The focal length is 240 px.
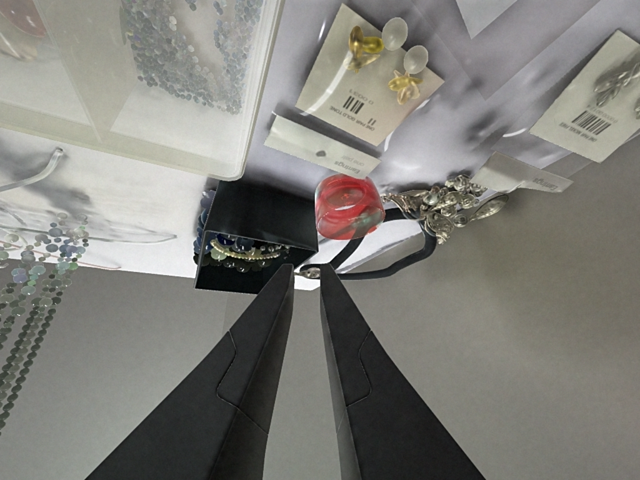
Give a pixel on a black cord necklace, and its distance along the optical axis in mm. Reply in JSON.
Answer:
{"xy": [434, 223], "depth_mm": 184}

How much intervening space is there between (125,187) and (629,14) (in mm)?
246

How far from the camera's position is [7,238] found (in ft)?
0.459

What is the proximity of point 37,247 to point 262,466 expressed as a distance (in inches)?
12.40

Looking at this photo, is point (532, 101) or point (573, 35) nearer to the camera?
point (573, 35)

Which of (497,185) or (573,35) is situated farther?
(497,185)

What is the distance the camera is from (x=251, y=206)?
0.492 feet

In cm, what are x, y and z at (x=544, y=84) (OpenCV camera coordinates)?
(9.4, -6.5, 10.1)

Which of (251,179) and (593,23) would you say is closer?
(593,23)

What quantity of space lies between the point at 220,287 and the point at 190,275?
0.324 ft

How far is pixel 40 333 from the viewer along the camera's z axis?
0.139 m

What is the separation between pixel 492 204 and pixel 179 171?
208mm

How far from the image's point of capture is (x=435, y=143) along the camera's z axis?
128 millimetres

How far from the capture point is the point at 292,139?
0.116 metres

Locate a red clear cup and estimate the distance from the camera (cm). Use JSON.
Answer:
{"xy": [335, 185], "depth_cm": 14.2}

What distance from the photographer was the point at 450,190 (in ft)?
0.541

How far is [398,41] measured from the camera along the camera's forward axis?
0.076m

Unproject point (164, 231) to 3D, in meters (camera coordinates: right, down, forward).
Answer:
(-0.137, -0.007, 0.210)

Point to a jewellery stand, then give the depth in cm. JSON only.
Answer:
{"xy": [13, 235], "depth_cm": 14.2}

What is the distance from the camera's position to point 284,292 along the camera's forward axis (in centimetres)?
7.6
